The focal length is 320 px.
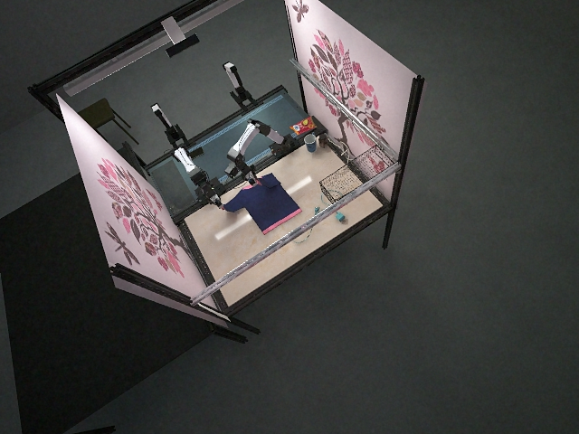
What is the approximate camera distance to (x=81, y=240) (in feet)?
7.68

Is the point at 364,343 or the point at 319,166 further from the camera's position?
the point at 364,343

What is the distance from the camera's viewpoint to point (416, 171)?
9.503 feet

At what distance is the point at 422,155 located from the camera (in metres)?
2.95

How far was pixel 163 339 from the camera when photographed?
6.296ft

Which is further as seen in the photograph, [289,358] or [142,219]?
[289,358]

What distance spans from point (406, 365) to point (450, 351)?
1.050 feet

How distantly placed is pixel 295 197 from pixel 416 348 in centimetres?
136.8

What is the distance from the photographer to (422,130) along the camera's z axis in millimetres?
3075

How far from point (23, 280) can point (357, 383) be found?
2450 mm

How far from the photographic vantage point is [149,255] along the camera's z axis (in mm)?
1423

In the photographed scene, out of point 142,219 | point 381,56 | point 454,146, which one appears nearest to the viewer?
point 381,56

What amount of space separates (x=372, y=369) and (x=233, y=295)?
1.16 m

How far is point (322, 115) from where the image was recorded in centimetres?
224.7

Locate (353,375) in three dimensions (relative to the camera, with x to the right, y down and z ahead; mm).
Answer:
(448, 1115, 2281)

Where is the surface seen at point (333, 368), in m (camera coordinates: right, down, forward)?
(0.314, 1.084, 2.323)

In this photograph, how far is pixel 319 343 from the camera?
2.41 m

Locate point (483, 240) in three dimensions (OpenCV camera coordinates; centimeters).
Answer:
(151.1, 18.7, 252.8)

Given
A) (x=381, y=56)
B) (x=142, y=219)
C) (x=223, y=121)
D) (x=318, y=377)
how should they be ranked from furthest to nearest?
(x=223, y=121)
(x=318, y=377)
(x=142, y=219)
(x=381, y=56)

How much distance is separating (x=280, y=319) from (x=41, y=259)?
5.875 feet

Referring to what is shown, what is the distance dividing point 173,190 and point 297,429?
1.85 metres

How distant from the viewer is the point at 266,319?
255.8 cm

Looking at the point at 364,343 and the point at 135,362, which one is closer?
the point at 135,362
